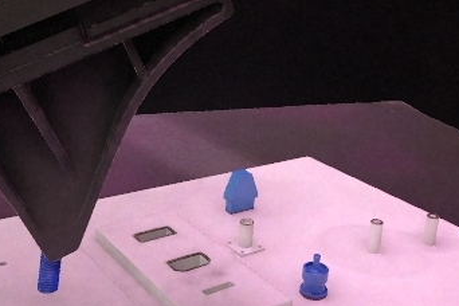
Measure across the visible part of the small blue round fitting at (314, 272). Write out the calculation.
Physical size ≈ 2.4 cm
Opposite edges: (312, 300), (316, 253)
Apparent size = √((316 - 312)² + (300 - 253)²) = 47 px
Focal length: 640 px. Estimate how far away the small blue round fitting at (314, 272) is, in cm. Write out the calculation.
Depth = focal length · physical size / apparent size = 640 · 2.4 / 47 = 32.7 cm
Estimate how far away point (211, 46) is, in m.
1.079
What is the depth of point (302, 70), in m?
1.082
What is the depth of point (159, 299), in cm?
30.9
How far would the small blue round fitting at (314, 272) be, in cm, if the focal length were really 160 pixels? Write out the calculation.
Depth = focal length · physical size / apparent size = 160 · 2.4 / 47 = 8.2 cm
